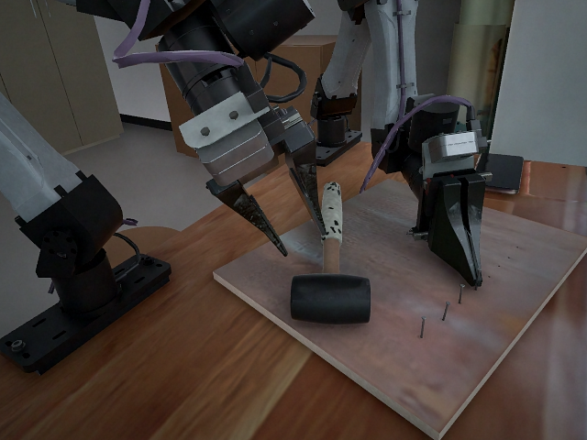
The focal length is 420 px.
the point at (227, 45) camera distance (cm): 34.0
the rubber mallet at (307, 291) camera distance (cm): 42.3
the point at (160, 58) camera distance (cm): 22.0
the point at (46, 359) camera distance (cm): 42.5
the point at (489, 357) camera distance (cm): 39.6
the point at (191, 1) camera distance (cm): 31.4
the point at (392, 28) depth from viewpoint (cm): 57.6
